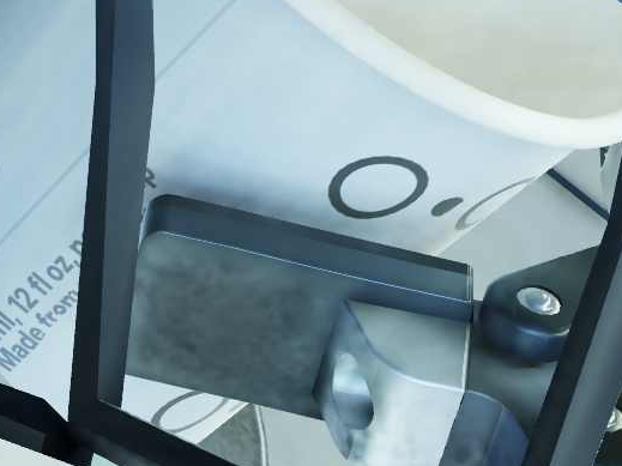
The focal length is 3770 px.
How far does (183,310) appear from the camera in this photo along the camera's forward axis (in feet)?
1.38

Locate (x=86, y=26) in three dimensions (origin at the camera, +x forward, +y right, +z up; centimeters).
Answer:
(42.8, -2.5, 2.3)

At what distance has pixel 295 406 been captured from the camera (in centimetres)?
42.9

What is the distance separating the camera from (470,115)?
1.382ft

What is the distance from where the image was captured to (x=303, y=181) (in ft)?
1.41

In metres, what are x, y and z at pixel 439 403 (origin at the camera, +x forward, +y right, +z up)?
(0.412, 0.014, -0.019)

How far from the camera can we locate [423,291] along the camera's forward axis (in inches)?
16.47

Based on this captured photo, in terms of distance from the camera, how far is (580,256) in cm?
42.7

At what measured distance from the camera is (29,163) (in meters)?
0.44

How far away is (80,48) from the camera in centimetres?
42.9

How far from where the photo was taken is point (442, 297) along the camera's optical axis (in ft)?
1.37

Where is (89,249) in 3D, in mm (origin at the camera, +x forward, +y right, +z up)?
(235, -14, -1)
